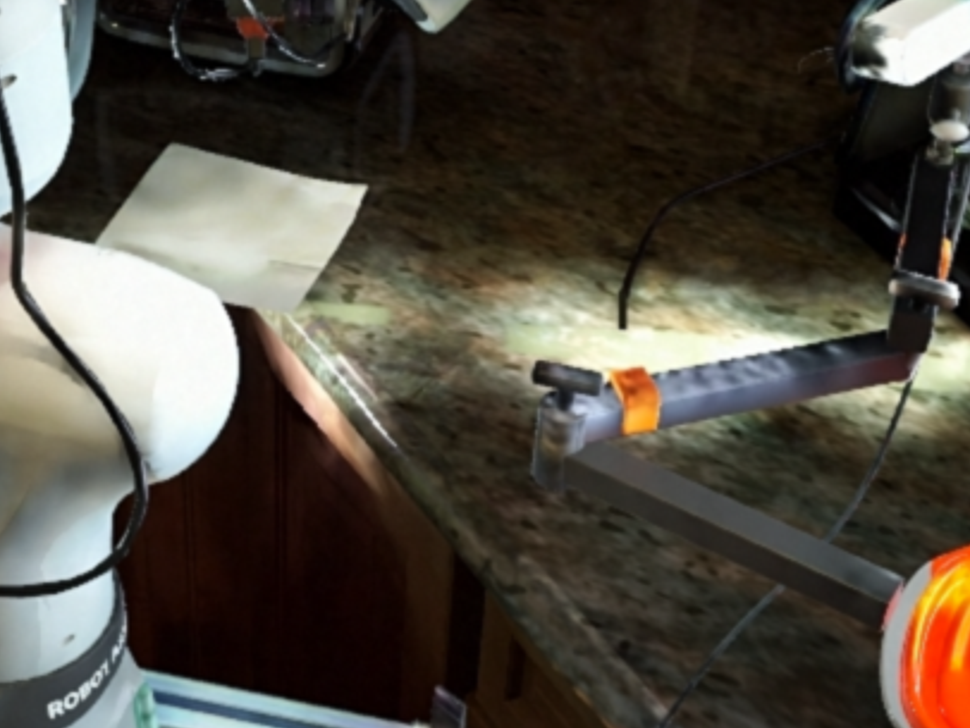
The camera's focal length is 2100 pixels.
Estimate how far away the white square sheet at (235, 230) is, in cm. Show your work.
Actual span: about 16.1 cm
Edges: (122, 205), (334, 252)
Apparent span = sqrt((334 - 122)^2 + (252 - 205)^2) = 217 px
Depth = focal length * actual span / apparent span = 2100 * 16.1 / 217 = 155.8 cm
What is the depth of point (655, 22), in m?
1.729
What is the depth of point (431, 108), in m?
1.624
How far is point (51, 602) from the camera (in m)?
1.071
